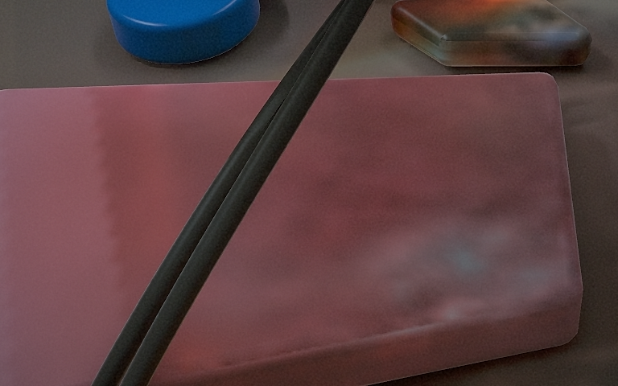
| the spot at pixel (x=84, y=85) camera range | 402 millimetres |
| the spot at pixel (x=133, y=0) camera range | 405 millimetres |
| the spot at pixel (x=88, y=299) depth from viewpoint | 285 millimetres |
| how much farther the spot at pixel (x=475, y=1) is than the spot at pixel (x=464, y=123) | 67 millimetres |
